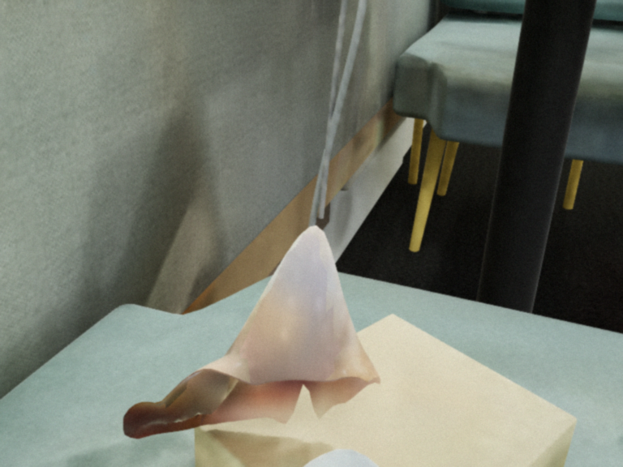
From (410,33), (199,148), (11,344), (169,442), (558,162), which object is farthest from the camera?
(410,33)

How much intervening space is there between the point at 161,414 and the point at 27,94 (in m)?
0.257

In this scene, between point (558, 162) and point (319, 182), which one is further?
point (319, 182)

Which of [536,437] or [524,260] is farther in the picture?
[524,260]

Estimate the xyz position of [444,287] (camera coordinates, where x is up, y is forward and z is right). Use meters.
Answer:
(-0.106, 1.369, 0.261)

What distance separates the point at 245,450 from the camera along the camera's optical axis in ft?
0.799

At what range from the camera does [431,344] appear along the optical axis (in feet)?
1.016

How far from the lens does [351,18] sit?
0.993 meters

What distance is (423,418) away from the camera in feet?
0.869

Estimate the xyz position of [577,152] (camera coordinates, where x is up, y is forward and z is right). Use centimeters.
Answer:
(12.7, 109.5, 41.8)

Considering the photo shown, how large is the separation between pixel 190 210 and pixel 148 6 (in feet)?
0.608

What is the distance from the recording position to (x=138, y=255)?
1.814 feet

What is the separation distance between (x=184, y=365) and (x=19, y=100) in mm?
181

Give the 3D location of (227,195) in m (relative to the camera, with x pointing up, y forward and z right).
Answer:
(0.038, 0.694, -0.084)

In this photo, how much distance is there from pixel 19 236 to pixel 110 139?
0.105 meters

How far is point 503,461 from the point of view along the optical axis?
24.7cm

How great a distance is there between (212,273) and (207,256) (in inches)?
1.02

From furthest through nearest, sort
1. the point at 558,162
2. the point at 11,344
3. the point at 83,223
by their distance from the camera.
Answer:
1. the point at 558,162
2. the point at 83,223
3. the point at 11,344

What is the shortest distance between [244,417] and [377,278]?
3.785 feet

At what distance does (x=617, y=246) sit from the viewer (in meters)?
1.552

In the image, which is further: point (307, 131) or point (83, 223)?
point (307, 131)

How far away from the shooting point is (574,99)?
2.453ft

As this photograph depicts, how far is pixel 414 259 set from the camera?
147.0 cm
